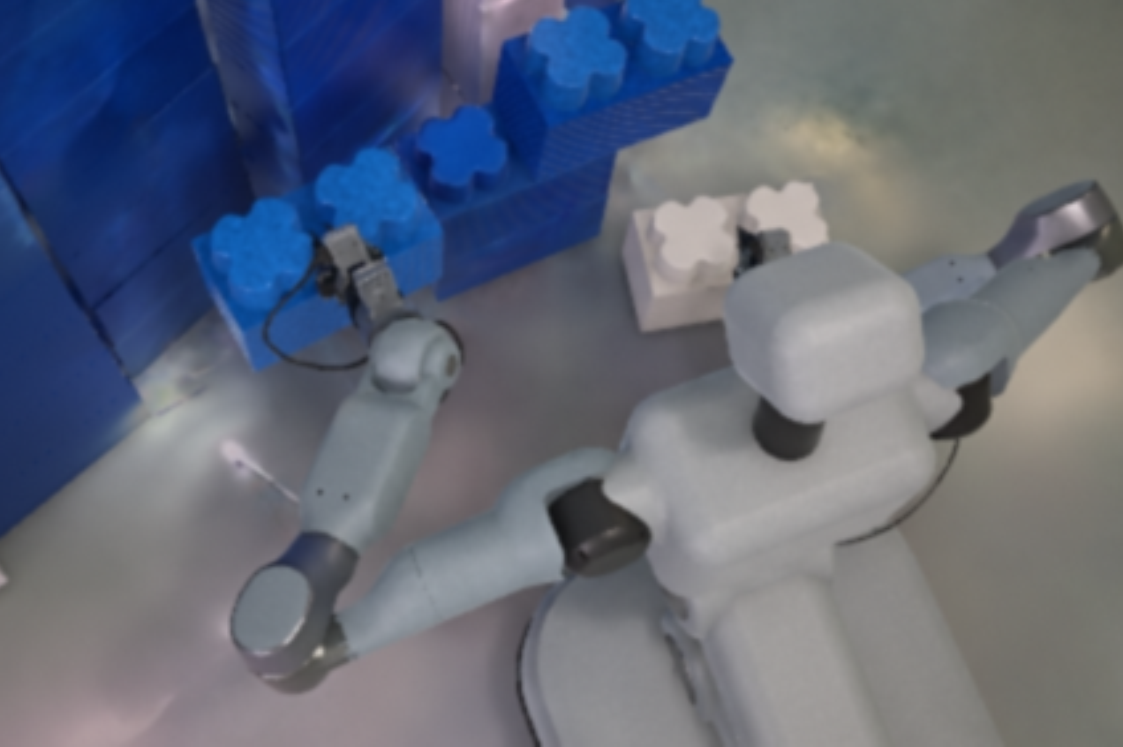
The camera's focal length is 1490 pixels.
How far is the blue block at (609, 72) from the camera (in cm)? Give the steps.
Real span ≈ 34.0 cm
Edge pixels: (498, 114), (717, 33)
Span in pixels = √((717 - 498)² + (114 - 33)²) = 233 px
Depth = focal length · real span / span in pixels = 1490 · 34.0 / 233 = 217.4 cm
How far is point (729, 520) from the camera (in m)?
1.509
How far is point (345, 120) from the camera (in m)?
2.189
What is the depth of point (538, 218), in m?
2.309
